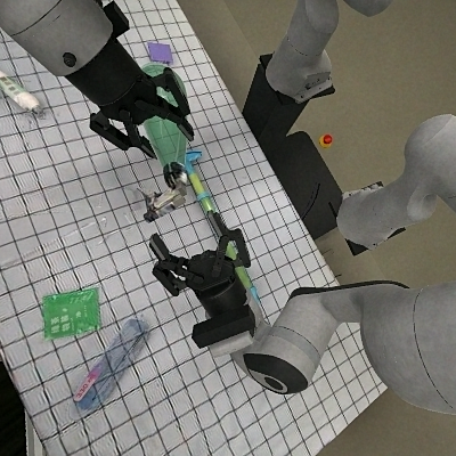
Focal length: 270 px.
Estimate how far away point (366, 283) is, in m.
0.388
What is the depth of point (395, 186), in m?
0.599
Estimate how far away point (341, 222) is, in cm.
77.9
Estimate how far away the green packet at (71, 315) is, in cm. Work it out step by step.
Actual span ≈ 8.7 cm
Opposite edges: (68, 293), (74, 334)
Apparent span = √((74 - 68)² + (334 - 293)²) = 41 px
Depth = focal length · actual span / apparent span = 270 · 8.7 / 41 = 57.3 cm
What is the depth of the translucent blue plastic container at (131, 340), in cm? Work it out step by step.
Actual span ≈ 5.6 cm
Opposite edges: (96, 361), (119, 377)
Apparent span = √((119 - 96)² + (377 - 361)²) = 28 px
Depth = focal length · actual span / apparent span = 270 · 5.6 / 28 = 54.0 cm
